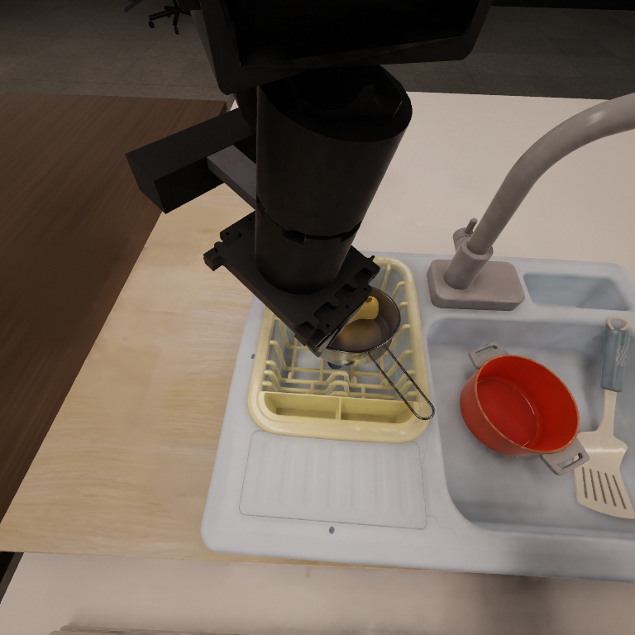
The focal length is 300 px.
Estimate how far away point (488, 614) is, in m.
0.253
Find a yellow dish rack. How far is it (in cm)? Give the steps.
Pixel: (271, 418)
Edges: (253, 362), (397, 443)
Size in the image = √((397 - 253)² + (443 - 362)²) = 165 px
Physical size ≈ 13.2 cm
Distance = focal length × physical size / size in the image = 300 × 13.2 / 165 = 24.0 cm
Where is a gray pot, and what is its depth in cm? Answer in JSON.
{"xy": [364, 342], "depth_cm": 30.3}
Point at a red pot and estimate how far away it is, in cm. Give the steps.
Pixel: (548, 425)
Edges: (505, 454), (547, 367)
Size in the image = √((547 - 505)² + (454 - 367)²) = 97 px
Physical size ≈ 9.1 cm
Distance = focal length × physical size / size in the image = 300 × 9.1 / 97 = 28.1 cm
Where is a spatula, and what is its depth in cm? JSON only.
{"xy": [601, 445], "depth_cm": 27.8}
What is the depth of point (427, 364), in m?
0.265
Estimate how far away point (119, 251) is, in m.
0.495
